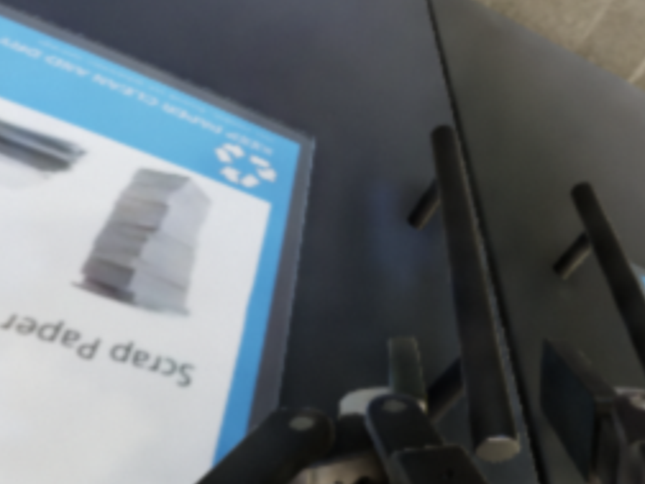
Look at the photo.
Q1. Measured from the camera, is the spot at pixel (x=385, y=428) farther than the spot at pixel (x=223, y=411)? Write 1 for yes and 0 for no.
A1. 0

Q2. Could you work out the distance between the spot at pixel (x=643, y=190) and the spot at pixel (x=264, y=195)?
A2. 32.3 cm.

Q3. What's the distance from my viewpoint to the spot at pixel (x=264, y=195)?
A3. 22.3 cm.

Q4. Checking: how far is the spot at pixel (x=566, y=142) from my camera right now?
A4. 41.8 cm.

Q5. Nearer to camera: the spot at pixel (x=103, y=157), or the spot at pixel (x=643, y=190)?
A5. The spot at pixel (x=103, y=157).

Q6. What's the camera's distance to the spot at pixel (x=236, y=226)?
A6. 20.6 cm.

